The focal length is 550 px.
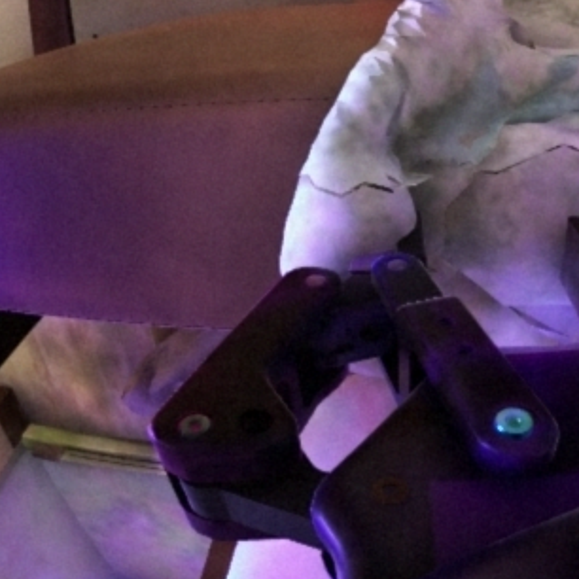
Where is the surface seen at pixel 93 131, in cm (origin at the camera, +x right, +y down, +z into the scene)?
(-7.4, -5.5, 19.0)

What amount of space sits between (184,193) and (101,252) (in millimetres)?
48

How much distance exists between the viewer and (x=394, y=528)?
0.067 meters

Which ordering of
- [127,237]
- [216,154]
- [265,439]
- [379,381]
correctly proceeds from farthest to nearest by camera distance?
[379,381] > [127,237] > [216,154] > [265,439]

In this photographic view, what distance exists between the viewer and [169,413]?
88 millimetres

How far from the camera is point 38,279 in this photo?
231 millimetres

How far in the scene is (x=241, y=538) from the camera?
0.093 meters

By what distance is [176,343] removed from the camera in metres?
0.518

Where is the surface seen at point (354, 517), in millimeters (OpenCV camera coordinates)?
(8, 31, 70)

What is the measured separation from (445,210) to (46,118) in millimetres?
153

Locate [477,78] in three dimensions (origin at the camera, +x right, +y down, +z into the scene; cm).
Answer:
(5.4, -6.2, 14.5)

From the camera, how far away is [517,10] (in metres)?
0.169

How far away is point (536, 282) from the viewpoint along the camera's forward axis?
0.509 feet

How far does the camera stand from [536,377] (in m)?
0.088

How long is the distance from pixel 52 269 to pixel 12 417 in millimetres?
1400

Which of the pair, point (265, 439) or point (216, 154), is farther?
point (216, 154)

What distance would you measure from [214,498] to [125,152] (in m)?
0.141

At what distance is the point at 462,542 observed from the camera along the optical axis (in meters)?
0.063

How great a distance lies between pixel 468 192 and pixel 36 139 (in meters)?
0.162

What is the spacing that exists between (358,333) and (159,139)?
107 mm

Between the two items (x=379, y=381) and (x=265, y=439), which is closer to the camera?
(x=265, y=439)

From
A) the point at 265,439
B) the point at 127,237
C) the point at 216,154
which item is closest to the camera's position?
the point at 265,439
